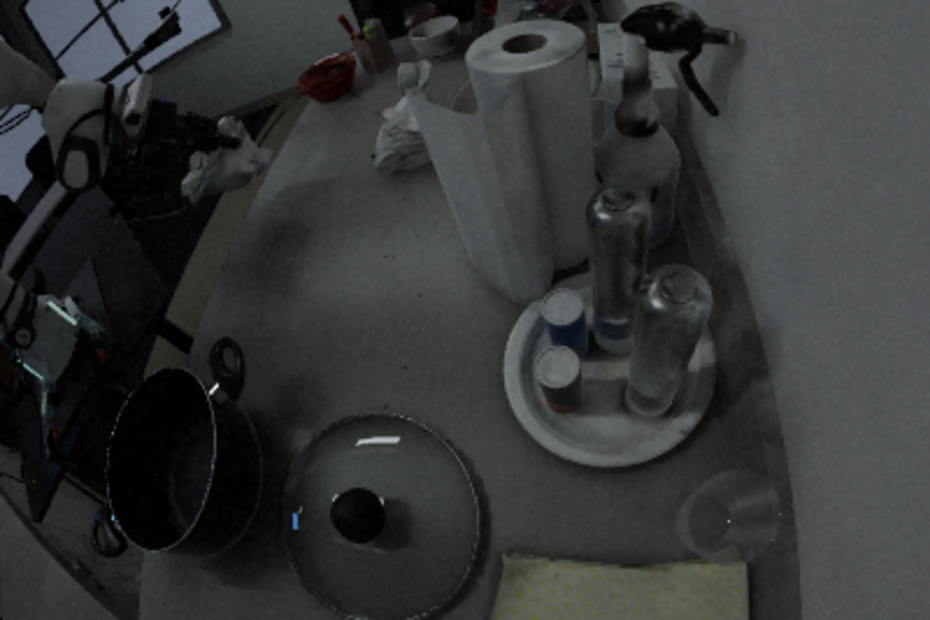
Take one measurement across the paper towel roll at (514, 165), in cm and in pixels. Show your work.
Real size ~ 15.7 cm
Endpoints: (446, 193), (592, 135)
Size in the image = sqrt((592 - 446)**2 + (193 - 135)**2) = 157 px
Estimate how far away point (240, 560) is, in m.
0.366
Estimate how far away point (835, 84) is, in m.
0.180
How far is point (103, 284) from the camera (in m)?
0.665
